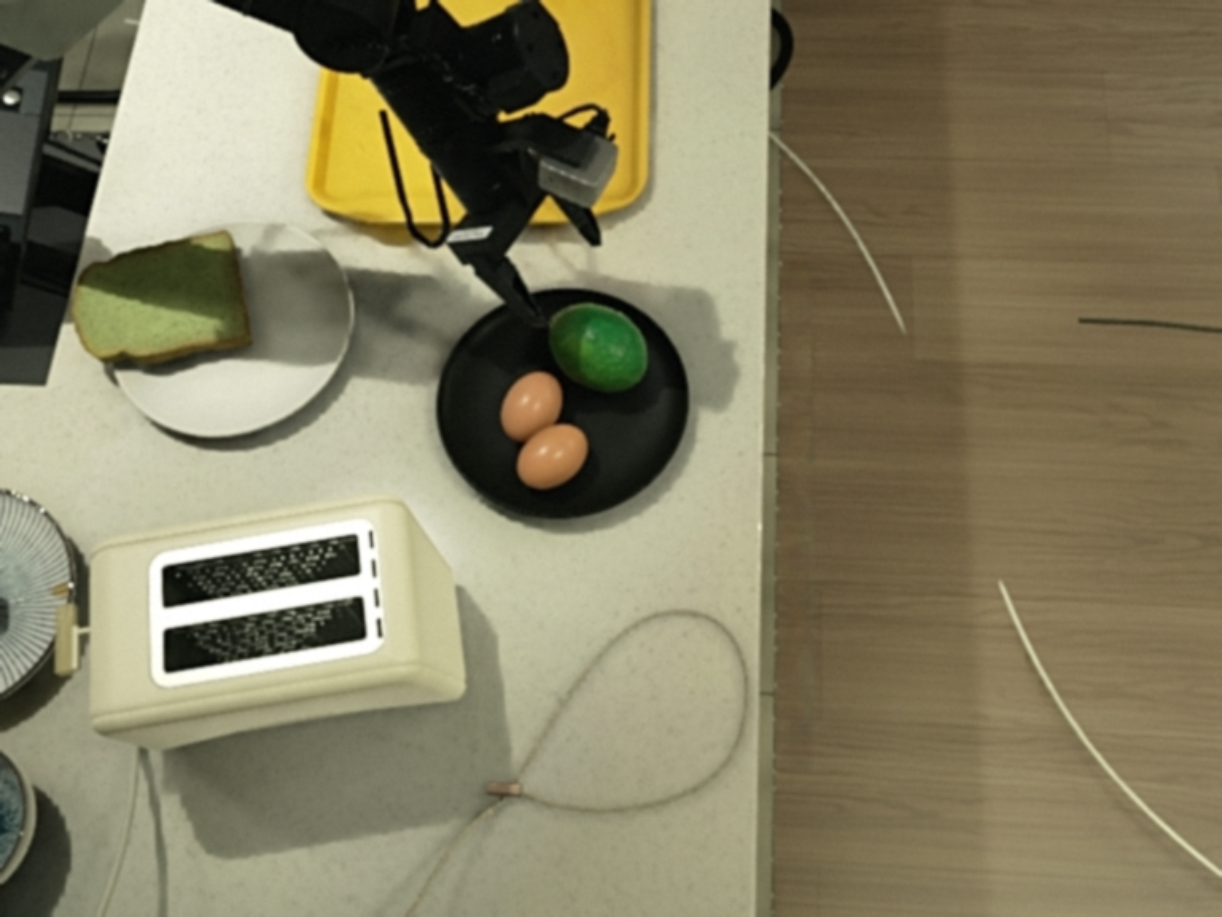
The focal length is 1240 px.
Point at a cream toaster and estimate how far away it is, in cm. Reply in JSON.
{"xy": [233, 659], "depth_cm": 89.3}
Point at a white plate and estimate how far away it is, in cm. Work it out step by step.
Position in the image: (311, 338)
Opposite edges: (188, 434), (297, 229)
Span in pixels = √((297 − 188)² + (434 − 229)²) = 232 px
Actual span ≈ 20.0 cm
Depth = focal length × actual span ÷ span in pixels = 1240 × 20.0 ÷ 232 = 106.9 cm
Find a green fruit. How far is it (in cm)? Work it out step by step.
Position in the image: (587, 357)
Opposite edges: (550, 347), (645, 347)
Span in pixels = 645 − 550 = 95 px
Actual span ≈ 7.5 cm
Depth = focal length × actual span ÷ span in pixels = 1240 × 7.5 ÷ 95 = 97.9 cm
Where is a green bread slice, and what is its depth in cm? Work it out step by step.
Position in the image: (116, 322)
Opposite edges: (73, 319), (244, 286)
Span in pixels = √((244 − 73)² + (319 − 286)²) = 174 px
Actual span ≈ 13.7 cm
Depth = focal length × actual span ÷ span in pixels = 1240 × 13.7 ÷ 174 = 97.6 cm
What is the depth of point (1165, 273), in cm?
198.8
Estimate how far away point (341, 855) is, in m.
0.880
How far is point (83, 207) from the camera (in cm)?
170.8
